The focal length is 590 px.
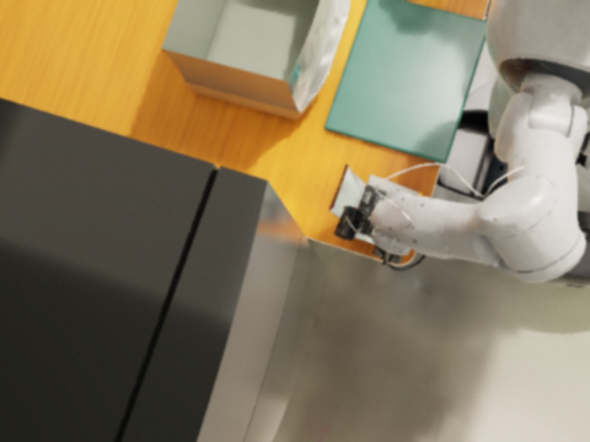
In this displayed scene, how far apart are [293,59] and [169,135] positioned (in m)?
0.393

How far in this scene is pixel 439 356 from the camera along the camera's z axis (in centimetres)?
216.4

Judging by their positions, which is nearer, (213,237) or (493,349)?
(213,237)

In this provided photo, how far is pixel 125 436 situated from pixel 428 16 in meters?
1.290

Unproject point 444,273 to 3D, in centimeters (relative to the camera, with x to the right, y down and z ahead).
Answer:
(55.7, 19.5, 220.8)

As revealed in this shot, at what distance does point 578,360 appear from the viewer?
210.7 cm

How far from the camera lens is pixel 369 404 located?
2.166 metres

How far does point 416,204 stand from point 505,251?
0.685ft

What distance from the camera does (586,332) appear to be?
211.8 cm

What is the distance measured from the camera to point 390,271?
7.324ft

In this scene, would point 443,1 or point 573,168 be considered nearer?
point 573,168

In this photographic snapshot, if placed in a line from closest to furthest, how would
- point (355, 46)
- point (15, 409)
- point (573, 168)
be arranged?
point (15, 409) → point (573, 168) → point (355, 46)

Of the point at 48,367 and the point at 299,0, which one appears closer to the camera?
the point at 48,367

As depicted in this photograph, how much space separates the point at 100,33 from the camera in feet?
5.484

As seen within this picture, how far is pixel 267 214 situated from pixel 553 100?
52.7 cm

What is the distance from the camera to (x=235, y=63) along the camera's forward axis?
1.609 m

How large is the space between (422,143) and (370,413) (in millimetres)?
1119

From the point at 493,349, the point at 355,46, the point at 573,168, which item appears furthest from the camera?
the point at 493,349

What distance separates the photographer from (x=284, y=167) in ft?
5.073

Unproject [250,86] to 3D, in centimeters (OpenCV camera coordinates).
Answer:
(-10.8, -32.4, 142.3)

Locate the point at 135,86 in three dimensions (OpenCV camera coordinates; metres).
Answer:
(-0.441, -0.373, 1.633)

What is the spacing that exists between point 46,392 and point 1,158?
0.979 ft

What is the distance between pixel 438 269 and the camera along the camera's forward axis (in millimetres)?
2213
